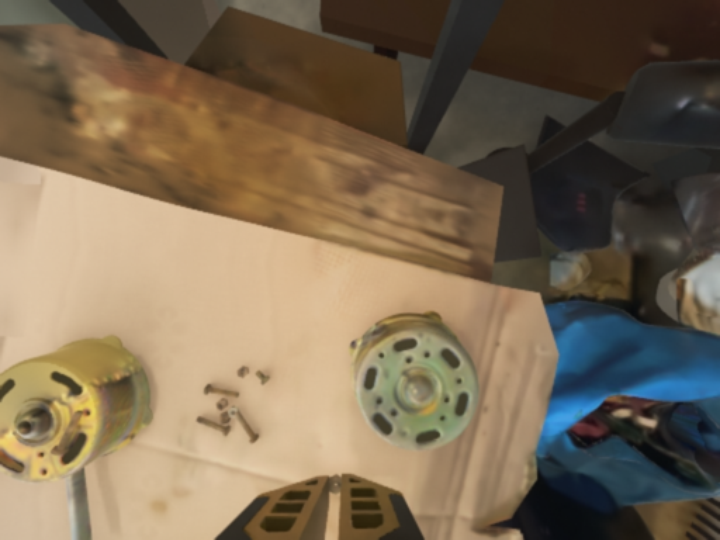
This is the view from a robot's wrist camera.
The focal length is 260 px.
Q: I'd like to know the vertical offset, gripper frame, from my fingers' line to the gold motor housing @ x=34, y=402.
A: Move 3.2cm up.
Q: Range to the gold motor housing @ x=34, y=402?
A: 15.4cm or so.
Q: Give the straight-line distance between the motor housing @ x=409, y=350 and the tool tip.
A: About 7.9cm.
